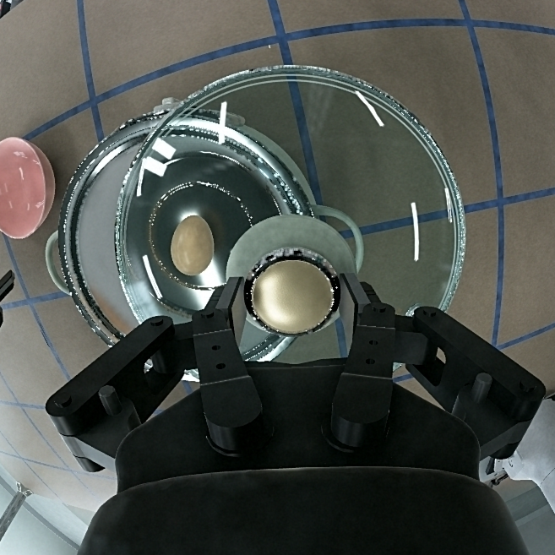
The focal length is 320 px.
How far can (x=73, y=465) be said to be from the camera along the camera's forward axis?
2.014ft

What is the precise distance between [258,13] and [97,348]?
0.522 meters

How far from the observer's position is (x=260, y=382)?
82mm

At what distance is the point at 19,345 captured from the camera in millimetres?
468

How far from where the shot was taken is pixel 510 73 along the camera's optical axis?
0.278 metres

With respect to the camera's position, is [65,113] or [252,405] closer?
[252,405]

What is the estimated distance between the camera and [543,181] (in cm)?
32.8

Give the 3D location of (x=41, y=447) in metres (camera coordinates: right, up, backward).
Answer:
(-0.612, -0.460, -0.602)

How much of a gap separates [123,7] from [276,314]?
416 millimetres

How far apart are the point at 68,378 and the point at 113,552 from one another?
611 millimetres

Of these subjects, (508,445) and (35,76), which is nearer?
(508,445)

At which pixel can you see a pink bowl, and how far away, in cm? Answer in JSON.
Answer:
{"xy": [15, 206], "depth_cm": 34.5}

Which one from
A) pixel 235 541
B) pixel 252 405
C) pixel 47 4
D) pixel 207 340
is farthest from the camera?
pixel 47 4

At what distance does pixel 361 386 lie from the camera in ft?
0.216

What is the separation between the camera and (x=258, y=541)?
0.022 m

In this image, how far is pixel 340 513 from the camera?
24 mm

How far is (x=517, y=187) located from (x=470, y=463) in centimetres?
43.1

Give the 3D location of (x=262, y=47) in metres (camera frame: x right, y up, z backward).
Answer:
(-0.017, 0.253, -0.291)
